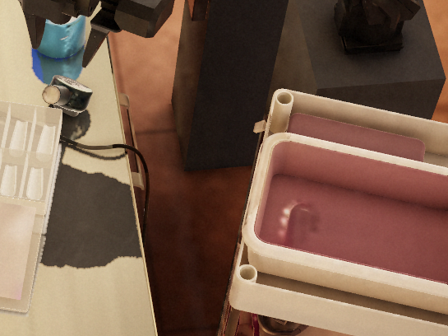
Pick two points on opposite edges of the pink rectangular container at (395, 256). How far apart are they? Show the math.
True span: about 13.7 cm
Edges: (340, 289), (371, 150)
Apparent span = sqrt((371 - 340)^2 + (289 - 150)^2) = 142 px
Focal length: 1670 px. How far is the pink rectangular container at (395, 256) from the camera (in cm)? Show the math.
Depth = focal length * true span / apparent span = 1670 * 13.7 / 142 = 161.1 cm
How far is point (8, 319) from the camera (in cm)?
158.3
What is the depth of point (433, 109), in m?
1.817
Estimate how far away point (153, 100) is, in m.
2.757
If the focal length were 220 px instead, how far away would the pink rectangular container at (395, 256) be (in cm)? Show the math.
Depth = focal length * true span / apparent span = 220 * 13.7 / 142 = 21.2 cm
